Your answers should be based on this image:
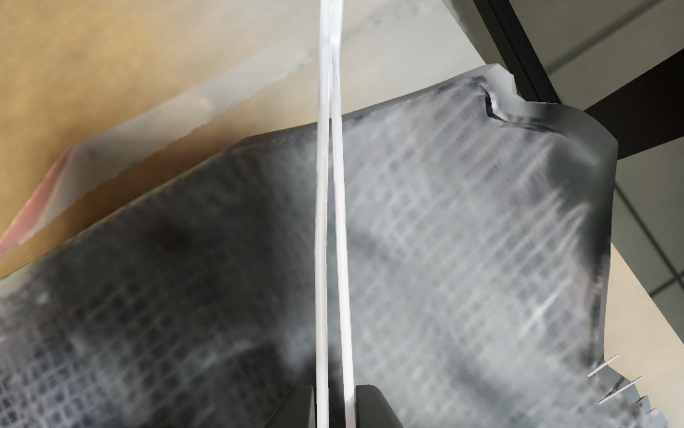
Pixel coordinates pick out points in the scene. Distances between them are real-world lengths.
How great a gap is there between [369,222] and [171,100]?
73mm

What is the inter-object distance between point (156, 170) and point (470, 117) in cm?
8.2

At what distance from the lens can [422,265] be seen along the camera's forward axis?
155 mm

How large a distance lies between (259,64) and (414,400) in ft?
0.30

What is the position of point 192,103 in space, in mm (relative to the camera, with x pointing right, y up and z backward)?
(-37, 27, -199)

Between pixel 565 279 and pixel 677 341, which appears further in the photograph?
pixel 677 341

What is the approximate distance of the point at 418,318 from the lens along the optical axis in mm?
156

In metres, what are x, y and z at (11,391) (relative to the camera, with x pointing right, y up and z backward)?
(-0.064, -0.035, -0.154)

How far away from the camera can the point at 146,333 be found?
0.15m

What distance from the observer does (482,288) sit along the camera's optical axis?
155mm

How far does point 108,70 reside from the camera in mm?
200

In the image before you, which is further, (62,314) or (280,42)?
(280,42)

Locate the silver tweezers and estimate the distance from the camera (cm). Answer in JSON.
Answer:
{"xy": [329, 70], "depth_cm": 11.8}

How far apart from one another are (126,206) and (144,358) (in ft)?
0.10

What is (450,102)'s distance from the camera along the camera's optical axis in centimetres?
16.0

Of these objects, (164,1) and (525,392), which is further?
(164,1)

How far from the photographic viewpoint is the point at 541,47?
1.05 m

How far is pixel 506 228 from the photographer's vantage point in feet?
0.51
